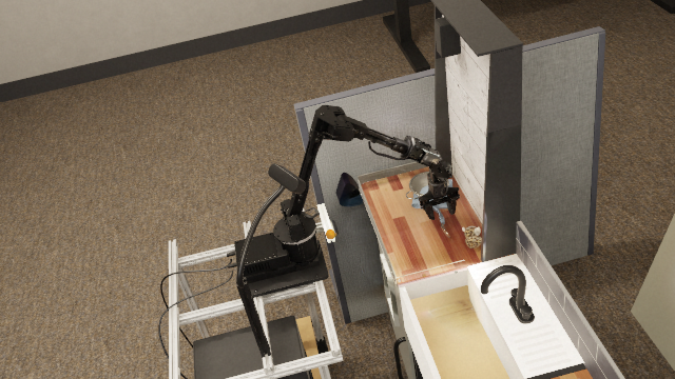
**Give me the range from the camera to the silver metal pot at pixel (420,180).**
Roughly 1.77 meters

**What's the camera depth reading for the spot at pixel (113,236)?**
Roughly 2.67 meters

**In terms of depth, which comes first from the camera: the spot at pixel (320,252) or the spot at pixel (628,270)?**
The spot at pixel (320,252)

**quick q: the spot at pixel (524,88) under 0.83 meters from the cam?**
No

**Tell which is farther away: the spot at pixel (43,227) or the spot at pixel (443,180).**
The spot at pixel (43,227)

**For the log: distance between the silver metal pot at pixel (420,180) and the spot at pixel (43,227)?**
Roughly 1.75 meters

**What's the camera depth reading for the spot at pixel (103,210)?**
Roughly 2.82 meters

